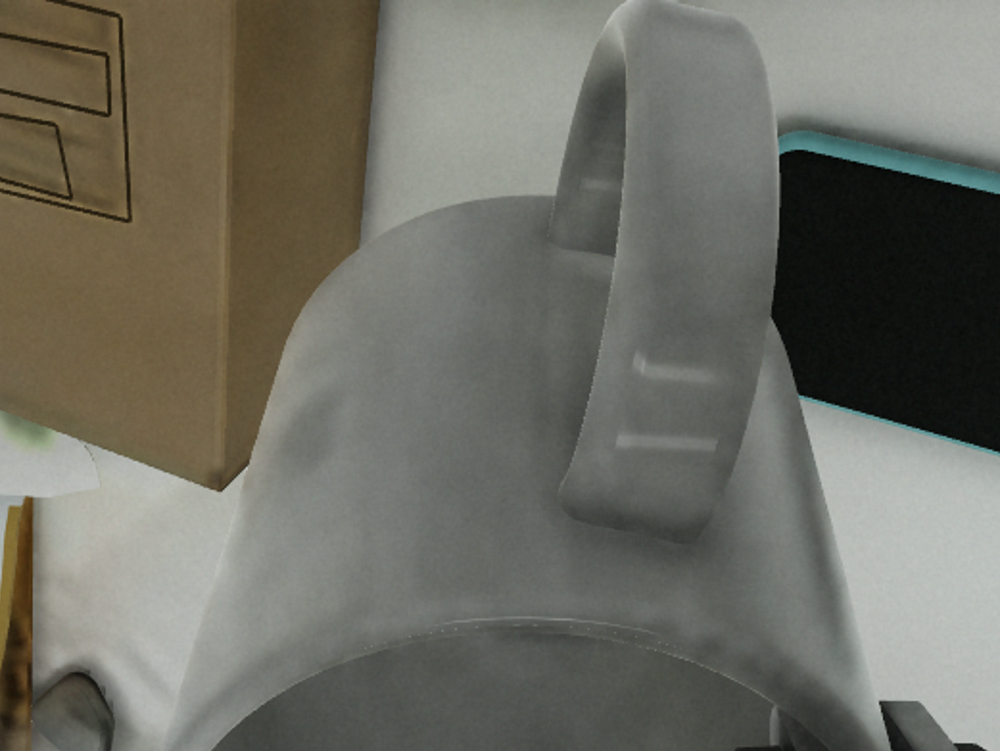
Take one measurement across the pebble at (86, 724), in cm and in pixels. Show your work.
True size ≈ 3.8 cm
Edge pixels: (49, 687), (111, 749)
Apparent size = √((111 − 49)² + (749 − 687)²) = 88 px
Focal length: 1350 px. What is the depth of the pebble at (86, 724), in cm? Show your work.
Depth = focal length × true size ÷ apparent size = 1350 × 3.8 ÷ 88 = 58.3 cm
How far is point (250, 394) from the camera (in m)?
0.36
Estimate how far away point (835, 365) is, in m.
0.36
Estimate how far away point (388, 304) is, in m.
0.18
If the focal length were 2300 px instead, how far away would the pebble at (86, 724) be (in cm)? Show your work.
Depth = focal length × true size ÷ apparent size = 2300 × 3.8 ÷ 88 = 99.3 cm
